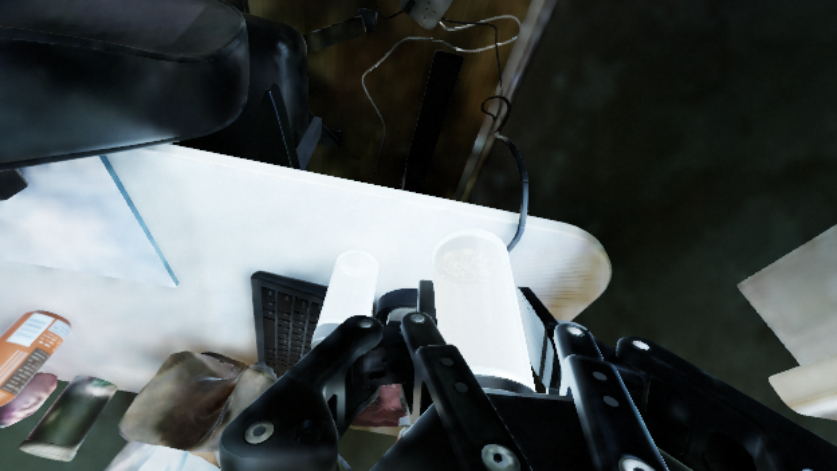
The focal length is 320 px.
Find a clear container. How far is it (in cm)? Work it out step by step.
Location: (361, 270)
Opposite edges: (328, 285), (374, 298)
Apparent span = sqrt((374 - 328)^2 + (298 - 285)^2) = 48 px
Physical span: about 4.2 cm
Depth = focal length * physical span / apparent span = 320 * 4.2 / 48 = 28.0 cm
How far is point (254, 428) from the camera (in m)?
0.068
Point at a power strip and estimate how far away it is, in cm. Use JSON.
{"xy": [425, 10], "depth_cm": 77.1}
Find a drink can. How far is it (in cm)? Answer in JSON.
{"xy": [2, 358], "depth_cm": 42.8}
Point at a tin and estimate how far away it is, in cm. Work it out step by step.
Location: (89, 404)
Opposite edges: (52, 405), (87, 433)
Apparent span = sqrt((87 - 52)^2 + (433 - 405)^2) = 45 px
Physical span: about 9.1 cm
Depth = focal length * physical span / apparent span = 320 * 9.1 / 45 = 64.7 cm
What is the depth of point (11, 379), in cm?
42.8
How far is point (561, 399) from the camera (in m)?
0.085
